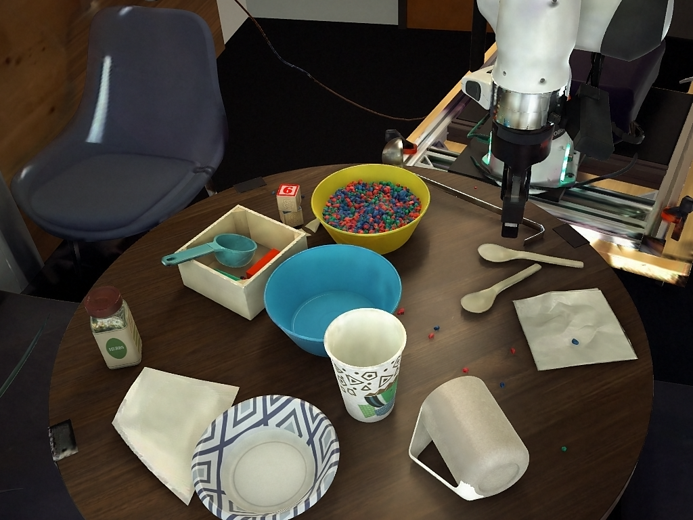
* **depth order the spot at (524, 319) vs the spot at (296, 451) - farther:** spot at (524, 319)
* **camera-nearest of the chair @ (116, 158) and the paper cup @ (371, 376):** paper cup
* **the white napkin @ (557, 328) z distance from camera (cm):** 88.1
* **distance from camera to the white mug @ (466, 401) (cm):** 71.5
